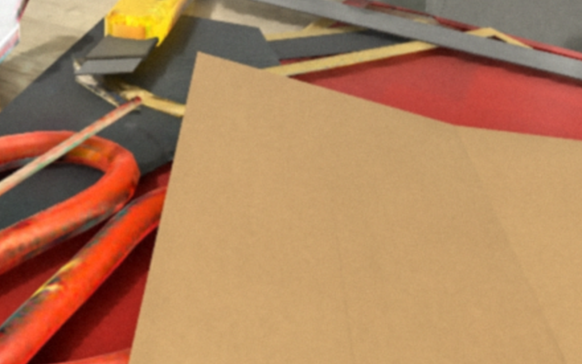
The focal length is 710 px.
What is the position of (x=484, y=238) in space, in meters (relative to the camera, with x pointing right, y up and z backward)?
(0.058, -0.017, -0.209)

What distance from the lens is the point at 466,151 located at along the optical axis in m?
0.259

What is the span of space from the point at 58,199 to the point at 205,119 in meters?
0.049

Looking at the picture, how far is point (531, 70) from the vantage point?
0.353 meters

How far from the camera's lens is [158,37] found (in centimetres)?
28.9

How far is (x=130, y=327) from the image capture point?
0.541 feet

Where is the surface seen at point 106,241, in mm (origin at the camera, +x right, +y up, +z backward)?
(-45, -14, -171)

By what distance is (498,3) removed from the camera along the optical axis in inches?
25.37

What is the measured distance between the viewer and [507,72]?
347 mm

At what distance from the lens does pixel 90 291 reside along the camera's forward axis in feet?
0.536

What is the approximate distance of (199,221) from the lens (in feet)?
0.566

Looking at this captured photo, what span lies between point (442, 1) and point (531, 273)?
1.662 ft

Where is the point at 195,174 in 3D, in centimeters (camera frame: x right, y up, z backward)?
(-2.6, 0.2, -19.0)

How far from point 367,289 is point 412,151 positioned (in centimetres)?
8.6

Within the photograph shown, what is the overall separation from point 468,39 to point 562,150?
10.8 centimetres

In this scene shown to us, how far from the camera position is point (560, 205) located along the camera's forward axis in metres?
0.236
